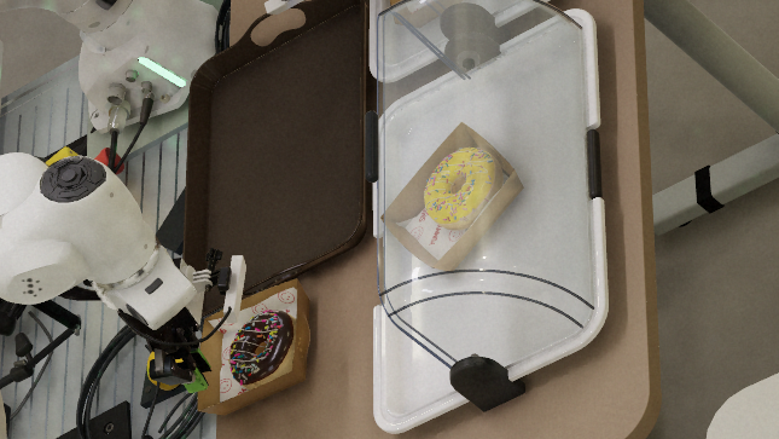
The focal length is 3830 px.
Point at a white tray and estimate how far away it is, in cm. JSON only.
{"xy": [475, 238], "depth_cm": 394.7}
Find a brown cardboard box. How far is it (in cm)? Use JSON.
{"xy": [284, 381], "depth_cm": 428.9}
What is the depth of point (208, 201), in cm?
456.4
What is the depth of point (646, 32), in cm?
557.4
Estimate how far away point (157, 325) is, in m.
4.101
